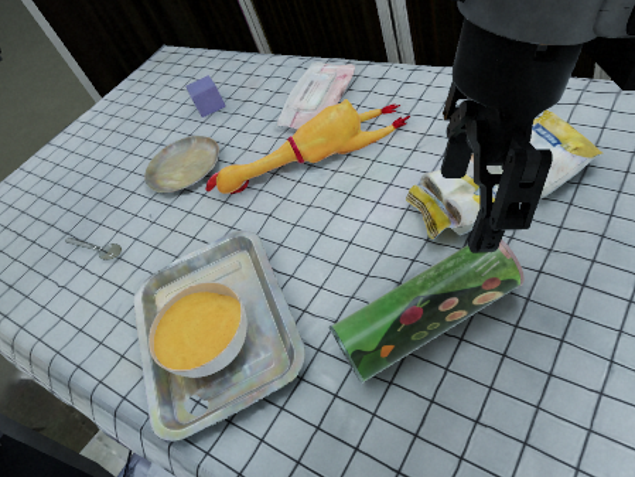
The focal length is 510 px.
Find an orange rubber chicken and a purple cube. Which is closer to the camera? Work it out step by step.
Orange rubber chicken: at (313, 145), depth ≈ 77.0 cm
Purple cube: at (211, 102), depth ≈ 95.1 cm
Comparison: 77.0 < 95.1
Answer: orange rubber chicken
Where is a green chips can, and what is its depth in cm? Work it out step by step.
Pixel: (366, 337)
Edge pixels: (345, 355), (511, 256)
Span in pixels = sqrt((511 - 345)^2 + (355 - 256)^2) = 193 px
Physical span ≈ 19.8 cm
Distance = focal length * physical span / span in pixels = 510 * 19.8 / 193 = 52.3 cm
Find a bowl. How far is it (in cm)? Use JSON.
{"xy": [236, 343], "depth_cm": 56.1}
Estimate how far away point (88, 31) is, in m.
1.275
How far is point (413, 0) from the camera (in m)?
1.089
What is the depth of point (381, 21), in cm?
110.7
